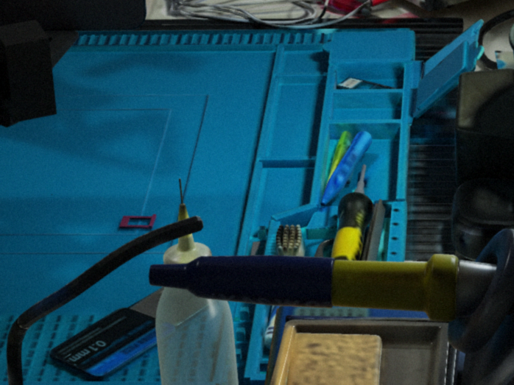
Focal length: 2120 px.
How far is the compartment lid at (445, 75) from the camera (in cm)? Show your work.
True span: about 5.4 cm
Edge pixels: (413, 105), (480, 45)
Span in pixels = sqrt((480 - 413)^2 + (105 - 45)^2) = 90 px
Distance = focal length * true span / span in pixels = 2120 * 5.4 / 90 = 127.2 cm
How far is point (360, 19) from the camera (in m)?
1.428
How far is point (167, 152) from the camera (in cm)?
125.6
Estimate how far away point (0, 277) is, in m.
1.131
